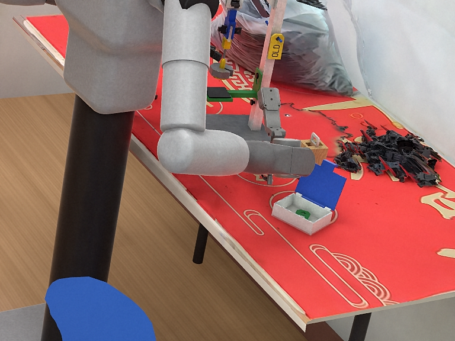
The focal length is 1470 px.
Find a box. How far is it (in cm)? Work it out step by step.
Position in the image: (317, 202)
Opposite edges: (290, 224), (340, 175)
Size in pixels = √((340 − 290)² + (224 − 175)²) = 70 px
True size ≈ 14.7 cm
Depth = focal length × true size / size in pixels = 1470 × 14.7 / 70 = 308.7 cm
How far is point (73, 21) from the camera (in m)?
2.979
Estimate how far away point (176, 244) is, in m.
4.449
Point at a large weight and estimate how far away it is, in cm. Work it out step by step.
Position in the image: (228, 70)
Opposite edges: (209, 70), (233, 70)
Size in pixels = 233 − 209 = 24 px
True size ≈ 5.4 cm
Depth = focal length × true size / size in pixels = 1470 × 5.4 / 24 = 330.8 cm
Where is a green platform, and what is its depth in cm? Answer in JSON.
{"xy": [215, 94], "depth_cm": 330.9}
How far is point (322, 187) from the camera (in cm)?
307.6
